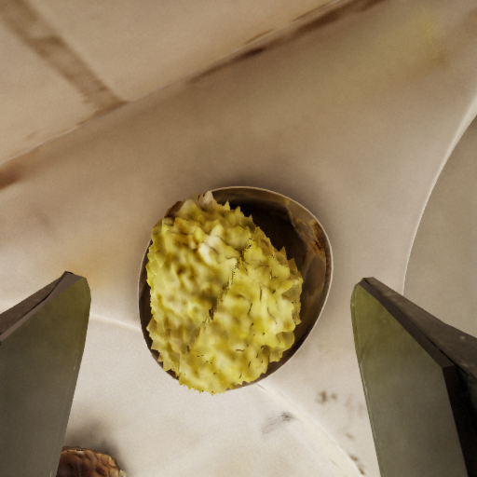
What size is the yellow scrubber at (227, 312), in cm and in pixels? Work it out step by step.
Real size ~ 7.2 cm
Edge pixels: (152, 241), (278, 360)
Size in the image = sqrt((278 - 152)**2 + (360 - 241)**2) = 173 px
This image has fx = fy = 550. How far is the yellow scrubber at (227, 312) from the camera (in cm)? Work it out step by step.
Distance = focal length * real size / size in the image = 550 * 7.2 / 173 = 22.9 cm
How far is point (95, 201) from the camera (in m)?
0.253
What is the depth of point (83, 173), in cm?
23.7
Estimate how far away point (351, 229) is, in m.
0.265
